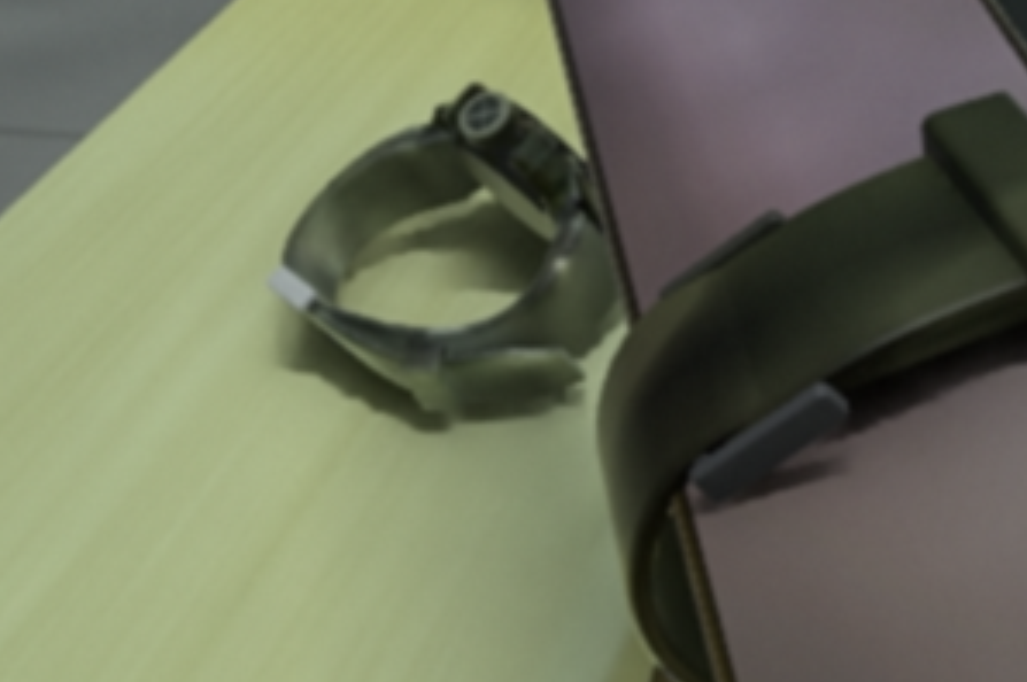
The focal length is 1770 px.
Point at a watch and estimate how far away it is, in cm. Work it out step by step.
Position in the image: (511, 156)
Edges: (385, 374), (561, 140)
Apparent size = sqrt((561 - 385)^2 + (374 - 140)^2) = 293 px
Physical size: about 6.4 cm
Distance = focal length * physical size / apparent size = 1770 * 6.4 / 293 = 38.7 cm
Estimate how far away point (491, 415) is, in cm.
37.7
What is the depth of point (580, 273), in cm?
38.2
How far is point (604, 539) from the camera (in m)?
0.346
